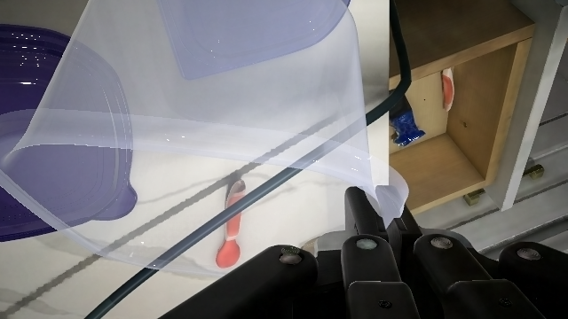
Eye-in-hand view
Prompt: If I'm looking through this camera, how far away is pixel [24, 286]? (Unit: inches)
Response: 16.7

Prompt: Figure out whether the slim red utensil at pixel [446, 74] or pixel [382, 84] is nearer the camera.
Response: pixel [382, 84]

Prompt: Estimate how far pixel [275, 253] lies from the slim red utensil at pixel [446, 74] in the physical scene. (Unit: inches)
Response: 25.1

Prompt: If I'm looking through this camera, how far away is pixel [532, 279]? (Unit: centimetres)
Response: 11.0

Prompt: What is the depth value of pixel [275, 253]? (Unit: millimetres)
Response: 117

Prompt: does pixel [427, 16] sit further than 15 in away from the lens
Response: yes

